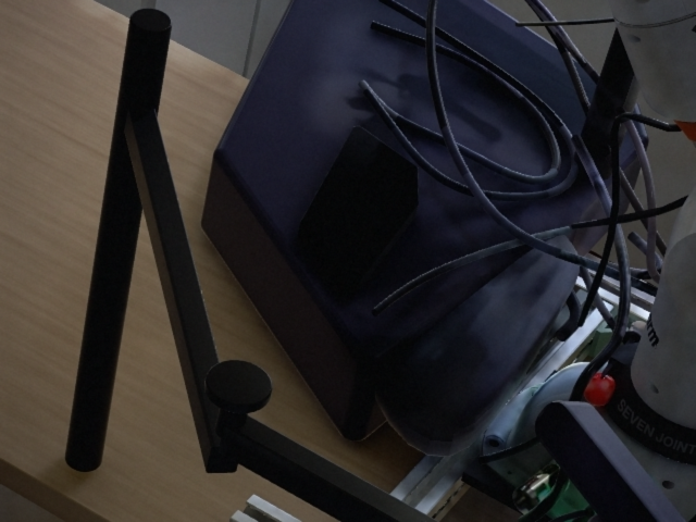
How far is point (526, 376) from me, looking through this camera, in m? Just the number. 2.46
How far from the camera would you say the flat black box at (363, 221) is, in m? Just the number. 2.44
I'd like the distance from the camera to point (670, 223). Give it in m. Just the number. 3.65
